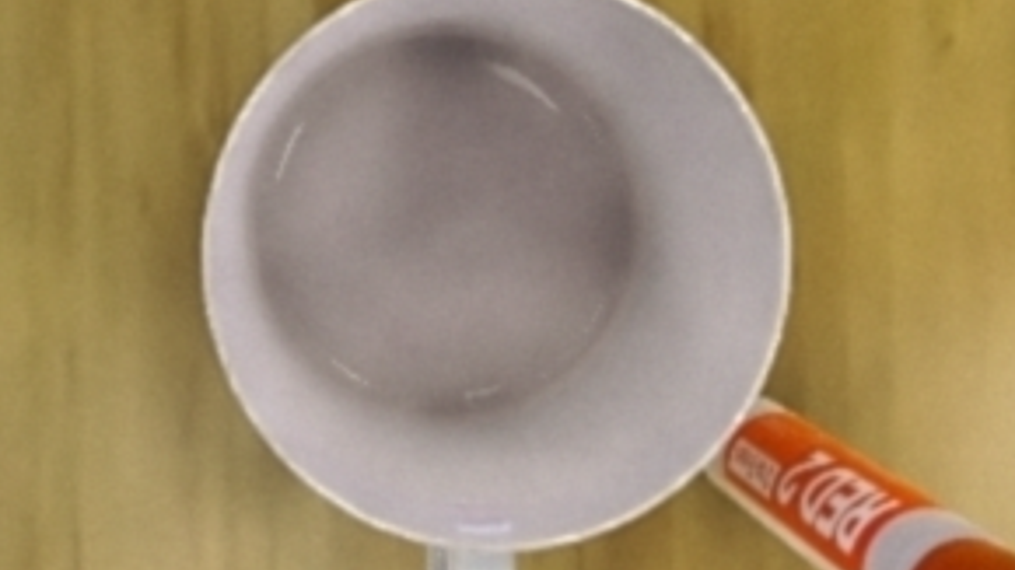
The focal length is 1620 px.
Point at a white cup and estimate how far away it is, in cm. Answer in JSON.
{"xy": [467, 361], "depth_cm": 27.0}
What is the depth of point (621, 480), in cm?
21.2
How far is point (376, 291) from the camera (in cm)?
26.9
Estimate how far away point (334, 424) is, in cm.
24.1
